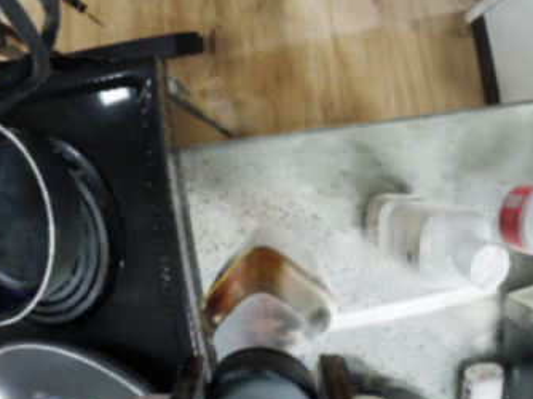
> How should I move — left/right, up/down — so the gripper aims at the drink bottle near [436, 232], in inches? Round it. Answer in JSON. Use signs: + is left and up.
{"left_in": -5, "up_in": 1}
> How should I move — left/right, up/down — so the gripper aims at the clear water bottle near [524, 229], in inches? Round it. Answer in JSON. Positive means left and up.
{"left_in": -9, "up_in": 1}
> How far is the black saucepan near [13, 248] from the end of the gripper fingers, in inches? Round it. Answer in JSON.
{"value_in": 14}
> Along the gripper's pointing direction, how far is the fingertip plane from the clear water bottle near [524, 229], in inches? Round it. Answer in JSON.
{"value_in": 6}
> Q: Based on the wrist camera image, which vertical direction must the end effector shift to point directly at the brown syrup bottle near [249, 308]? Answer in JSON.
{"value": "up"}
